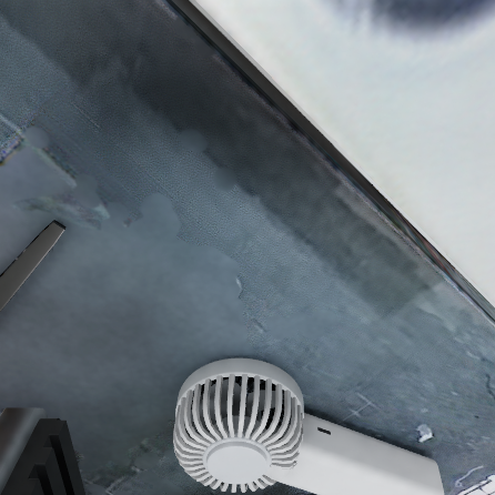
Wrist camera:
the tweezers camera range ... 27 cm.
left/right shift for the tweezers ... 14 cm to the left.
gripper lateral delta to the white handheld fan near column 214, row 428 ... 5 cm to the left.
sideways offset of pixel column 37, row 43 from fingertips ... 10 cm to the left.
Cam view up-or-down from the tool axis for pixel column 385, row 189 ... Up.
axial distance tip to the white handheld fan near column 214, row 428 ... 14 cm.
